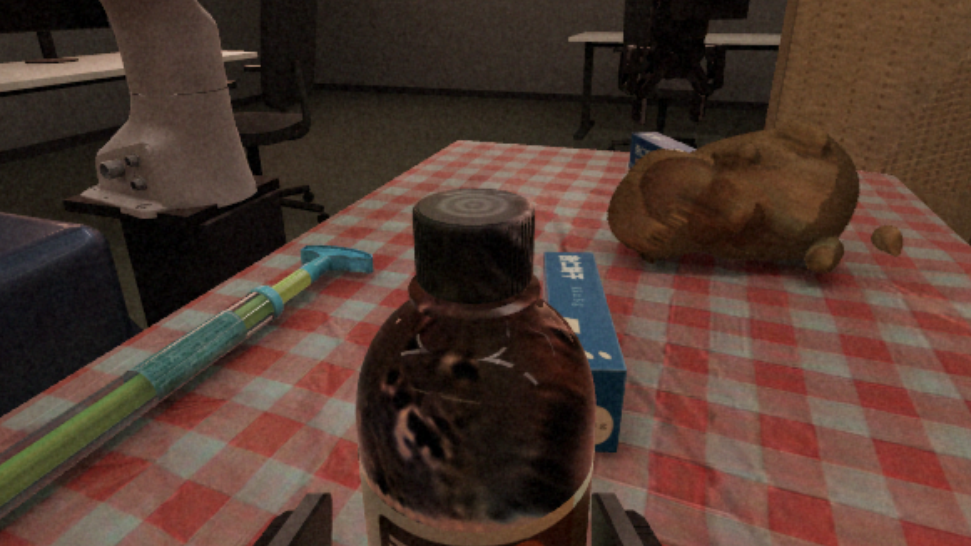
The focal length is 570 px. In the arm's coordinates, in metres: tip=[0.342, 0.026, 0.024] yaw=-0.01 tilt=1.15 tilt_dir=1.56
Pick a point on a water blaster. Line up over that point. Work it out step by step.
Water blaster: at (12, 475)
Where the gripper would land: below the picture
Offset right in the picture ≈ -0.233 m
Offset up in the picture ≈ 0.091 m
Picture right, in the arm's axes = (cos(yaw), sin(yaw)) = (cos(-0.01), sin(-0.01)) = (1.000, -0.010)
Picture up, in the arm's axes = (-sin(yaw), cos(yaw)) = (0.010, 1.000)
Move = offset right · picture right + offset up · picture up = -0.233 · (1.000, -0.010) + 0.091 · (0.010, 1.000) = (-0.232, 0.093) m
Goal = tip + move = (0.342, 0.026) + (-0.232, 0.093) = (0.110, 0.119) m
Distance to move = √((-0.232)² + 0.093²) = 0.250 m
Lined up before moving (within 0.02 m)? 0.250 ≥ 0.02, so no
